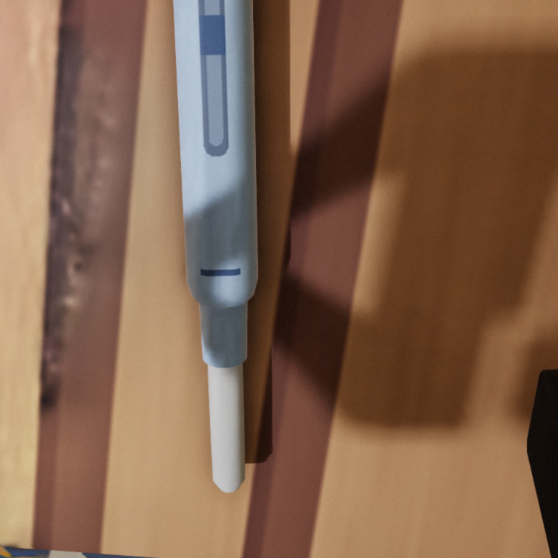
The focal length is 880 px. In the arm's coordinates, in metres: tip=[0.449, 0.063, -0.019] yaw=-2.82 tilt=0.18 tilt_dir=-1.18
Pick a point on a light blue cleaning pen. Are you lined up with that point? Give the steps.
Light blue cleaning pen: pixel (228, 278)
Where the gripper would land: (243, 302)
Gap right in the image ≈ -0.003 m
Gap up in the image ≈ 0.005 m
Image right, in the arm's axes = (cos(yaw), sin(yaw)) = (cos(-2.82), sin(-2.82)) = (-0.949, -0.316)
Image up, in the arm's axes = (-sin(yaw), cos(yaw)) = (0.316, -0.949)
Move = gap right × image right + gap up × image up = -0.003 × (-0.949, -0.316) + 0.005 × (0.316, -0.949) = (0.004, -0.004) m
Target = tip + move = (0.449, 0.063) + (0.004, -0.004) = (0.453, 0.059) m
Length of the move = √(0.004² + (-0.004)²) = 0.006 m
Lined up (within 0.02 m)? 0.006 < 0.02, so yes
